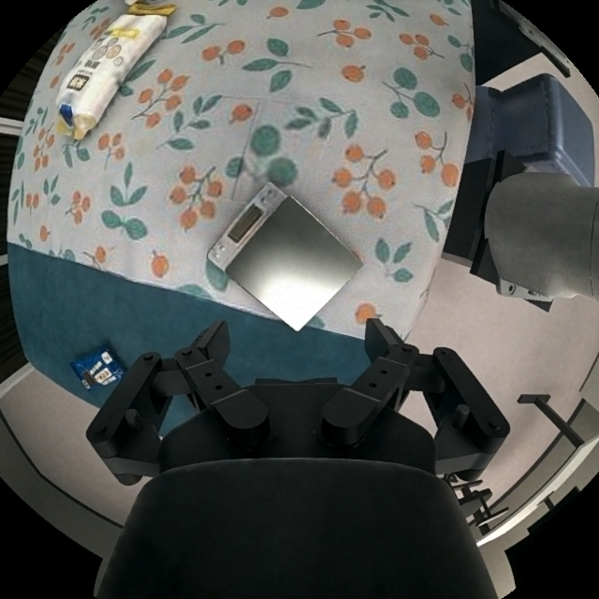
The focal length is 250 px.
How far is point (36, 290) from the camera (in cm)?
25.4
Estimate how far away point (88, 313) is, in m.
0.27
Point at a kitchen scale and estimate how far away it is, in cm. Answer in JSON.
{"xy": [277, 225], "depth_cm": 22.3}
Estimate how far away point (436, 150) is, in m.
0.21
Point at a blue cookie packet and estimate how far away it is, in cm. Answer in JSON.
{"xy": [90, 367], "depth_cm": 26.8}
